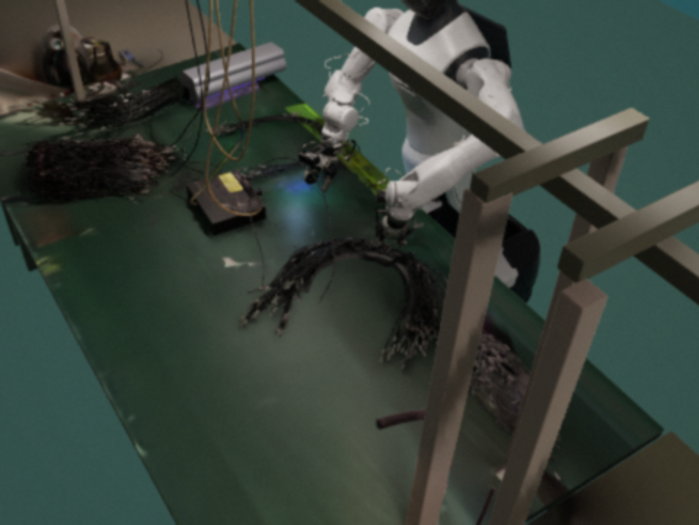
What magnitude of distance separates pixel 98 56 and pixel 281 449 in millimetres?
1999

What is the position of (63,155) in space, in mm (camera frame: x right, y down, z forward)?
(-1019, -381, 2882)

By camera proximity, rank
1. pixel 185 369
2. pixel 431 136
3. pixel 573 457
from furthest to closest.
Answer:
pixel 431 136
pixel 185 369
pixel 573 457

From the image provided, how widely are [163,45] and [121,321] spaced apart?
167.9 centimetres

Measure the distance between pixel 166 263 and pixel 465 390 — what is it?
1.349 meters

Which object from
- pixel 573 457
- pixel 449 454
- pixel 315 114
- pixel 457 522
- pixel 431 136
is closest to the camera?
pixel 449 454

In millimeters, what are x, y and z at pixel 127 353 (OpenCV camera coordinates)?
(-645, 265, 2361)

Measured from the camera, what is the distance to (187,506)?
2.015 metres

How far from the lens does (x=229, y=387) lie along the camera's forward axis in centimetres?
228.9

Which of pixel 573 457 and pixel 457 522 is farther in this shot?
pixel 573 457

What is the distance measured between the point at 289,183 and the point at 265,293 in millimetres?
573

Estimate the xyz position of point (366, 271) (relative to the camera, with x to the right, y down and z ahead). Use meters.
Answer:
(0.053, 0.030, 2.643)

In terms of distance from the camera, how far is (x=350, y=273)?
8.647 ft

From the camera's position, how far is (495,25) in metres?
2.584

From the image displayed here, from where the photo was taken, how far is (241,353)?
7.804ft

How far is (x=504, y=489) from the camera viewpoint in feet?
4.706

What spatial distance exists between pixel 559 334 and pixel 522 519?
0.501 meters

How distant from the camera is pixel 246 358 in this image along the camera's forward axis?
236.8 cm

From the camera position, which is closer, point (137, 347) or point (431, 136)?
point (137, 347)

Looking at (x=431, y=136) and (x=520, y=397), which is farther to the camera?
(x=431, y=136)

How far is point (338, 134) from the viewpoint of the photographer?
2.660m

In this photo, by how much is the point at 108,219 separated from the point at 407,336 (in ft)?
3.666

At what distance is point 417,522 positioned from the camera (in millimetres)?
1896
